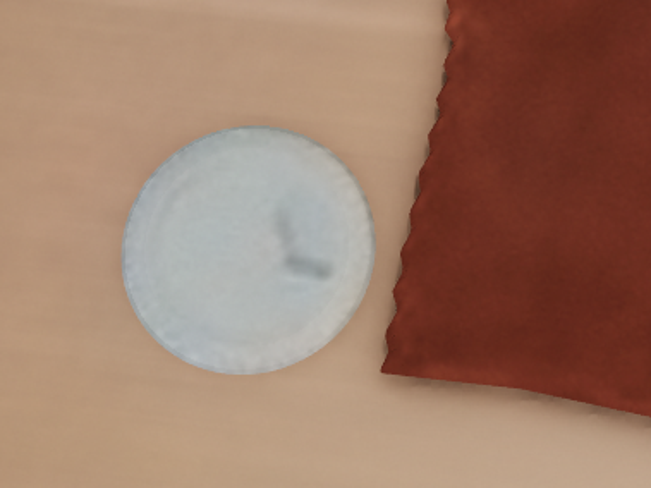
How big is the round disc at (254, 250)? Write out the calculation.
Real size ≈ 7.9 cm
Edges: (122, 250), (376, 250)
Size in the image = 376 - 122 = 254 px
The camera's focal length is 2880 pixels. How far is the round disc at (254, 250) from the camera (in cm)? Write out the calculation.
Distance from the camera = focal length · real size / size in the image = 2880 · 7.9 / 254 = 89.6 cm
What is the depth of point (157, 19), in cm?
90.7
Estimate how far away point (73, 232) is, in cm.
88.9
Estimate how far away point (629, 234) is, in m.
0.86
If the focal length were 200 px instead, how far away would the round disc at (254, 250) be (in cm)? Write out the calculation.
Distance from the camera = focal length · real size / size in the image = 200 · 7.9 / 254 = 6.2 cm
